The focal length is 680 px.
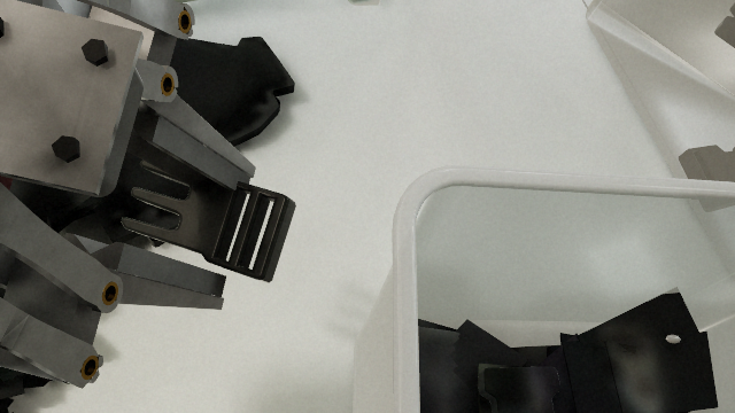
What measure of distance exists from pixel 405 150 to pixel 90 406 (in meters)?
0.245

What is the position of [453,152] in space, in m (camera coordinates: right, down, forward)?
(0.058, -0.037, 0.466)

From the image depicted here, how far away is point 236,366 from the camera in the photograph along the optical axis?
0.383m

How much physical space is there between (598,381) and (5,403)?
309mm

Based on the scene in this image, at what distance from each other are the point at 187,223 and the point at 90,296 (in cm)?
7.7

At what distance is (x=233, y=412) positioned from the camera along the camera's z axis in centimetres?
37.3

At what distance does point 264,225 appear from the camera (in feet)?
1.382

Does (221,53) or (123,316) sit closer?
(123,316)

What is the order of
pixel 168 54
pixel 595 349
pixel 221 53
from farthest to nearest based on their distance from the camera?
pixel 221 53 → pixel 595 349 → pixel 168 54

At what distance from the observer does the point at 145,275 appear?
194 millimetres

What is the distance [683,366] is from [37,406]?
34.4cm

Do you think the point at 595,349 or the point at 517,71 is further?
the point at 517,71

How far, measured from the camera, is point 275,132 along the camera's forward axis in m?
0.450

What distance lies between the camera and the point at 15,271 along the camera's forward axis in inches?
6.83

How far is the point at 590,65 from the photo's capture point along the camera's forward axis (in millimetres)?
518

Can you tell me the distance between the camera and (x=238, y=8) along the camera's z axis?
487mm

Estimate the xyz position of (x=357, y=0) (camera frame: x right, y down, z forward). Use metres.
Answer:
(-0.007, -0.151, 0.501)
